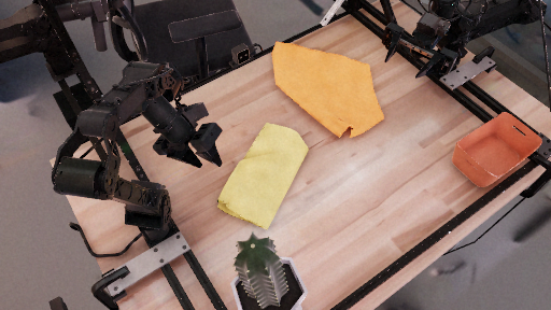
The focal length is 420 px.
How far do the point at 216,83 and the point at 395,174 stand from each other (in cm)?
57.2

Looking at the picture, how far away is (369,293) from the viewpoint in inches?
35.41

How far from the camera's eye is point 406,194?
1040 millimetres

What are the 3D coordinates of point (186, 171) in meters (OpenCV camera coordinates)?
(-0.226, 0.042, 1.079)

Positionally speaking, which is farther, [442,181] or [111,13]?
[111,13]

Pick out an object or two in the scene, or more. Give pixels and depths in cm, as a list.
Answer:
- green cactus (265,287): 68.3 cm
- orange towel (335,103): 119.0 cm
- orange-red basket (503,150): 110.8 cm
- yellow towel (272,154): 108.6 cm

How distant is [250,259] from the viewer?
0.60 m

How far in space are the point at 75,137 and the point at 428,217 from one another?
2.553ft

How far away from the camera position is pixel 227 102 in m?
1.21

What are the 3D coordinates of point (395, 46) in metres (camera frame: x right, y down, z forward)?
(0.297, -0.267, 1.048)

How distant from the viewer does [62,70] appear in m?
1.23

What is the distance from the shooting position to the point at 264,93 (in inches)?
48.33

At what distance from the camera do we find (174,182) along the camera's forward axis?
106.2cm

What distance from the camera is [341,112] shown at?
117.2cm

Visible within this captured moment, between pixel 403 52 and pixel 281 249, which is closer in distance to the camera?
pixel 281 249

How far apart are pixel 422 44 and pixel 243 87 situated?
19.73 inches

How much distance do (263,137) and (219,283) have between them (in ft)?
1.31

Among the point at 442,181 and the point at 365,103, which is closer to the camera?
the point at 442,181
